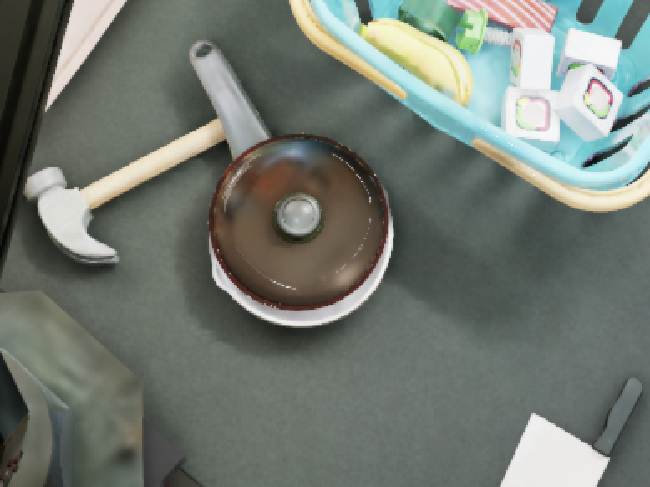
the brown lid near 294,196 width, estimated: 11.2 cm.
Euclidean the brown lid near 294,196–the frying pan near 219,74: 10.5 cm.
